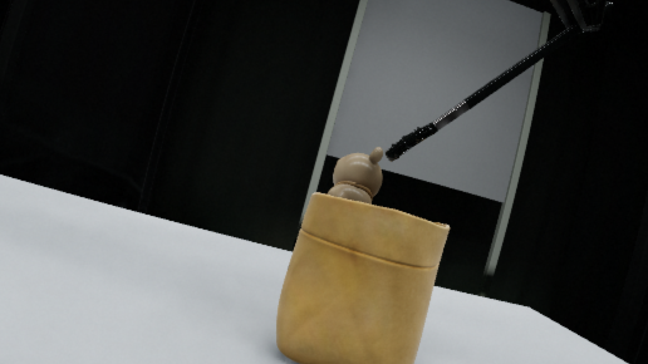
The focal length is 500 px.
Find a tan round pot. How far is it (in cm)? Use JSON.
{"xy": [351, 334], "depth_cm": 20.6}
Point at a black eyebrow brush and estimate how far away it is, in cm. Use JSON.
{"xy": [485, 93], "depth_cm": 23.3}
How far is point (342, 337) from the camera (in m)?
0.207
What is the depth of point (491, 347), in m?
0.337
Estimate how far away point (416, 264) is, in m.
0.206
